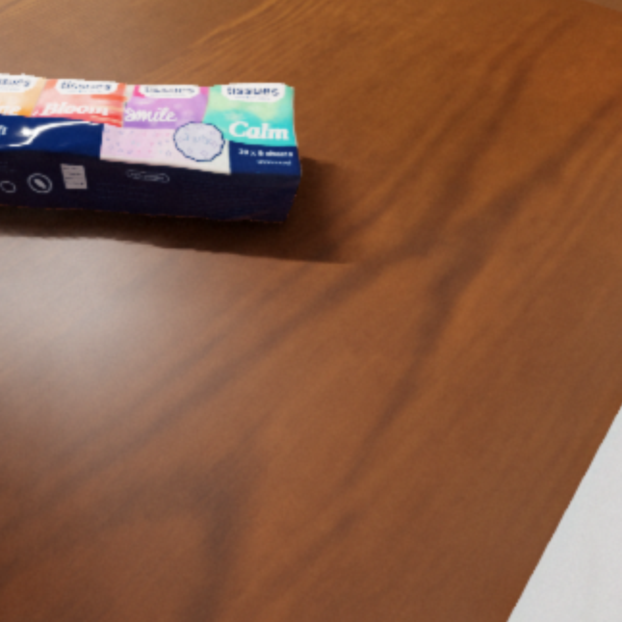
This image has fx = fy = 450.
Prompt: Say which is nearer to the lens: the spot at column 563, row 16 or the spot at column 339, row 468.
Response: the spot at column 339, row 468

Prompt: Which of these two is further from the camera: the spot at column 557, row 332, the spot at column 180, row 285?
Response: the spot at column 557, row 332

Prompt: How far is the spot at column 16, row 411 from where the picture was taken?
Response: approximately 217 mm

